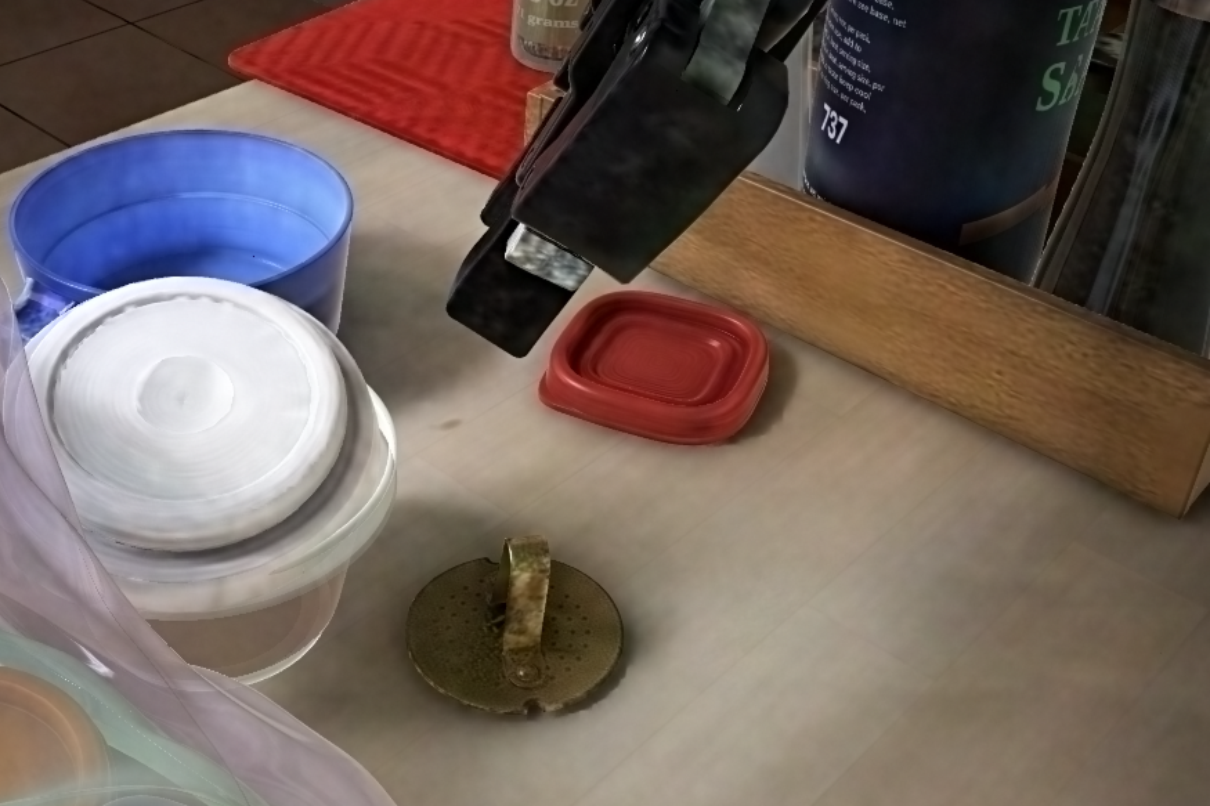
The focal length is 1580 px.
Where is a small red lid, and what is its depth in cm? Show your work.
Pixel: (647, 353)
Edge pixels: (558, 338), (760, 395)
Span in the image = √((760 - 558)² + (395 - 338)²) = 210 px
Real span ≈ 6.8 cm
Depth = focal length × real span / span in the image = 1580 × 6.8 / 210 = 51.2 cm
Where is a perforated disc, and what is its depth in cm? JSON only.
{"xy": [535, 602], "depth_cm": 40.9}
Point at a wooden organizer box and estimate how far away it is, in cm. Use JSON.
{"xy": [888, 289], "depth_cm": 51.1}
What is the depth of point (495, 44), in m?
0.736
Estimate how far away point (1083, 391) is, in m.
0.477
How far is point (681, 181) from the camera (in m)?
0.274
